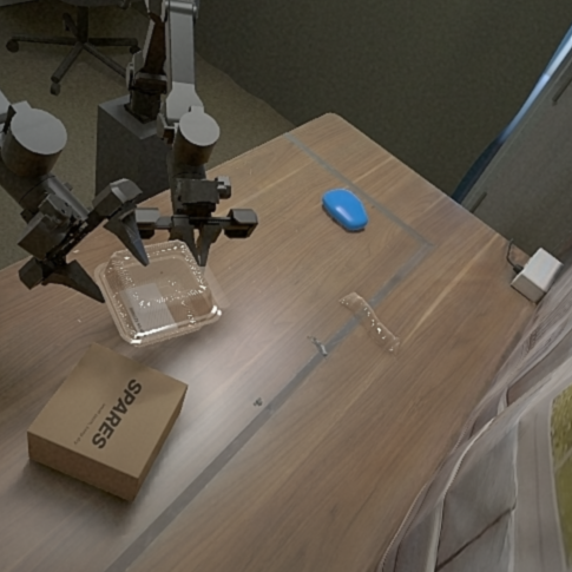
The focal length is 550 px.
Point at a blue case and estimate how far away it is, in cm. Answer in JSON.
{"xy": [355, 212], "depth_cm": 122.8}
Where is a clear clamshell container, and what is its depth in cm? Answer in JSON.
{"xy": [171, 310], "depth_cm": 69.8}
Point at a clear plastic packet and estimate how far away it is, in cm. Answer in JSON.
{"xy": [354, 302], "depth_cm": 107.7}
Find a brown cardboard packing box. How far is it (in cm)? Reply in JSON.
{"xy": [114, 416], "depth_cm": 71.4}
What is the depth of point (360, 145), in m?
1.462
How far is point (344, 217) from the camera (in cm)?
121.4
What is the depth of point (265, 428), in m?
0.866
